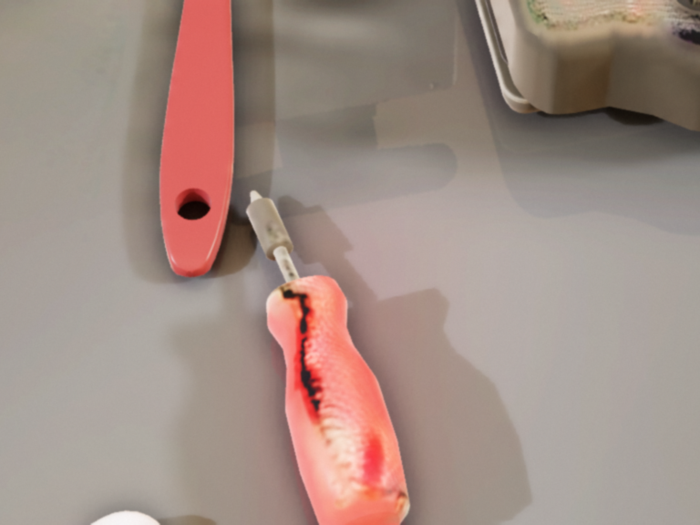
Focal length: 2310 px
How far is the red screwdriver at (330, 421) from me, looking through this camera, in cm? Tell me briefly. Somewhere near 52.9 cm.
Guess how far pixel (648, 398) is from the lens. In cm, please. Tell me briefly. About 55.5 cm from the camera.
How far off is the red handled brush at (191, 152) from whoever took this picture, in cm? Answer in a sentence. I'd estimate 58.4 cm.
